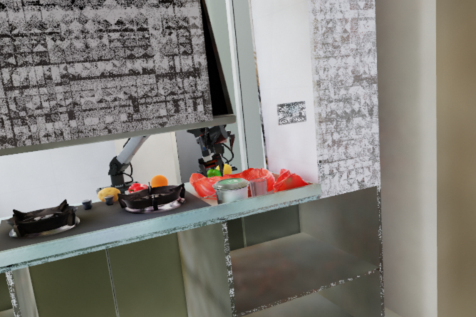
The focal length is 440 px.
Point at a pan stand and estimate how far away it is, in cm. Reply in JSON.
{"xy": [138, 205], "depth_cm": 163.2}
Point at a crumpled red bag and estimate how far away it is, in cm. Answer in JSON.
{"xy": [283, 182], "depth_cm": 163.6}
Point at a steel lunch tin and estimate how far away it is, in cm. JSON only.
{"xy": [226, 195], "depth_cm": 158.2}
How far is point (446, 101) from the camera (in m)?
1.806
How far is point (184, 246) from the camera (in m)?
2.047
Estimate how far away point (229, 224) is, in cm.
224.3
